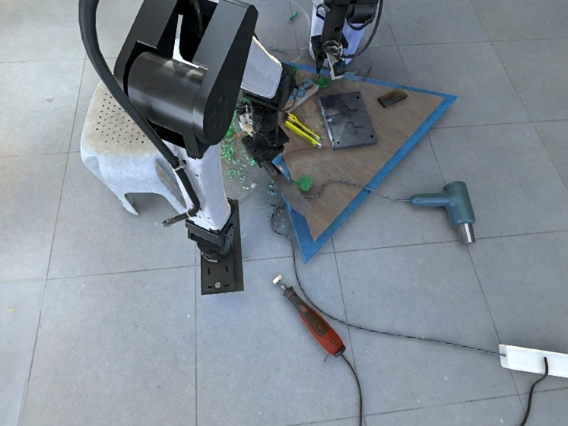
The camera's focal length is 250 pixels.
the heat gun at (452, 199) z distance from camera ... 756 millimeters
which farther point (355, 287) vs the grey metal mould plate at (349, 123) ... the grey metal mould plate at (349, 123)
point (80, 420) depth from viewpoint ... 517 millimeters
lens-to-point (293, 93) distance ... 836 millimeters
